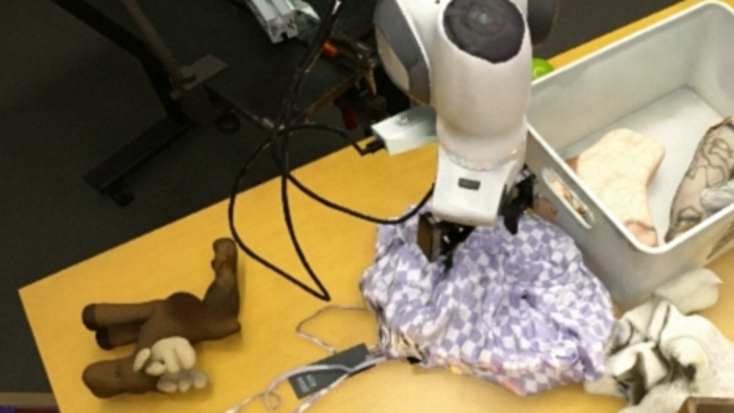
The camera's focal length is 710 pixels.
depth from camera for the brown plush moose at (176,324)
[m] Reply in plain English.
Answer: The camera is separated from the brown plush moose at (176,324) by 0.873 m.
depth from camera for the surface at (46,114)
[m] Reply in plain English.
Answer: The camera is separated from the surface at (46,114) by 2.292 m.
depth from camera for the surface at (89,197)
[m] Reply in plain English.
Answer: The camera is separated from the surface at (89,197) by 2.085 m.
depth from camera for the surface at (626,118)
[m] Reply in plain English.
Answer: The camera is separated from the surface at (626,118) by 1.058 m.
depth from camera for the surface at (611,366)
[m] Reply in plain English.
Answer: The camera is separated from the surface at (611,366) by 0.777 m.
